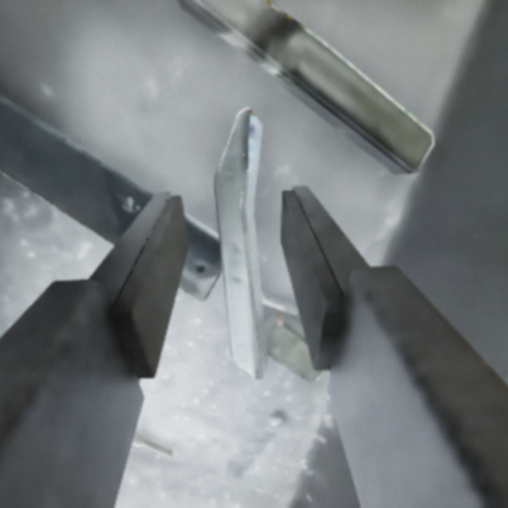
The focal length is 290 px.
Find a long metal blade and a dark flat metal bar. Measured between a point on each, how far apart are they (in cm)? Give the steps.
Long metal blade: pixel (229, 199), depth ≈ 9.4 cm
Dark flat metal bar: pixel (48, 148), depth ≈ 10.3 cm
Gap in the image plane ≈ 6.7 cm
Depth gap = 10.3 - 9.4 = 0.9 cm
Straight-line distance = sqrt(gap in the image plane^2 + depth gap^2) = sqrt(6.7^2 + 0.9^2) = 6.8 cm
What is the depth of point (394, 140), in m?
0.091
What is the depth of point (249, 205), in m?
0.097
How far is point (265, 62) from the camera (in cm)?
8.9
